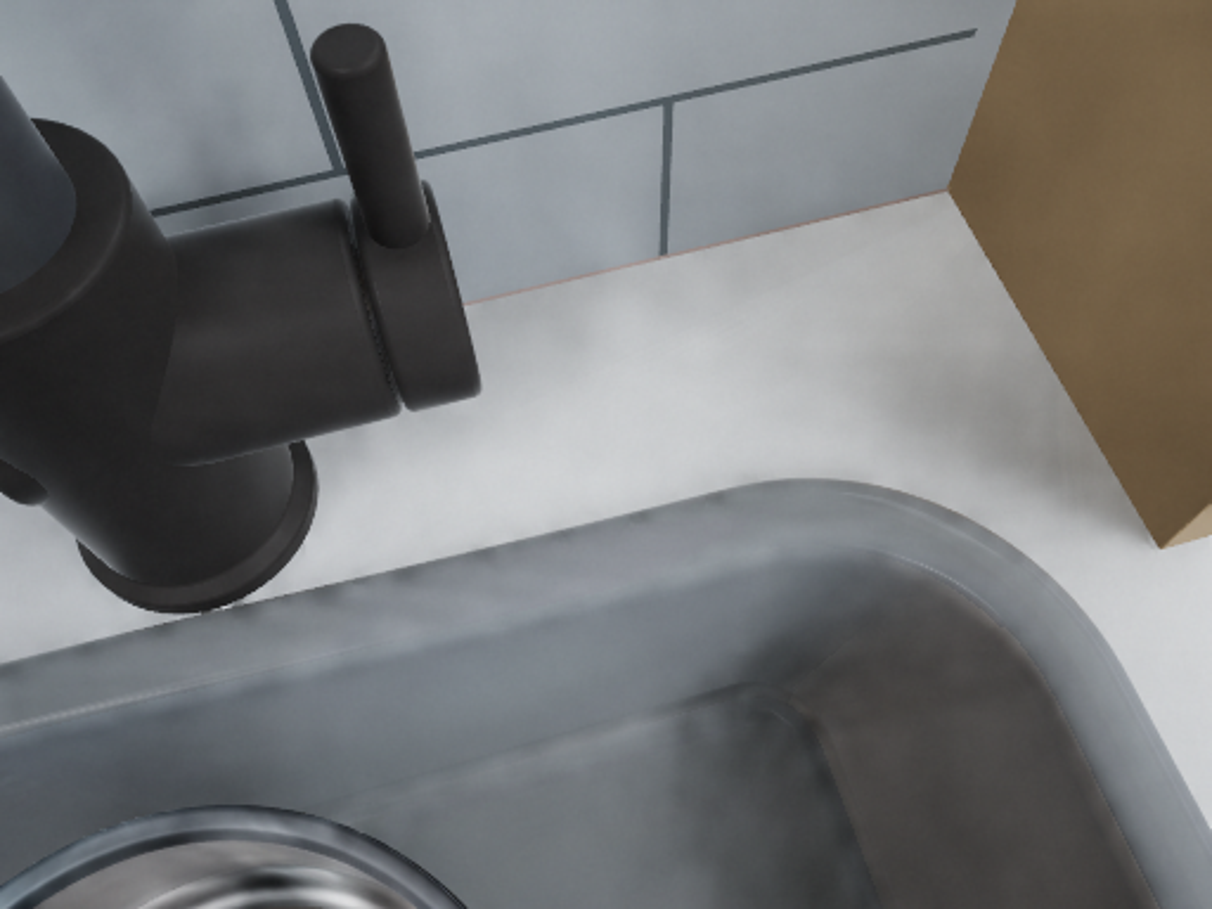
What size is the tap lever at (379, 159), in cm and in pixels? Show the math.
Actual size ≈ 4.6 cm
Edge pixels: (344, 23), (442, 404)
Apparent size = √((442 - 344)² + (404 - 23)²) = 393 px
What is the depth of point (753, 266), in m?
0.186
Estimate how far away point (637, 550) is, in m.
0.153
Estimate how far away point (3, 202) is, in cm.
9.7
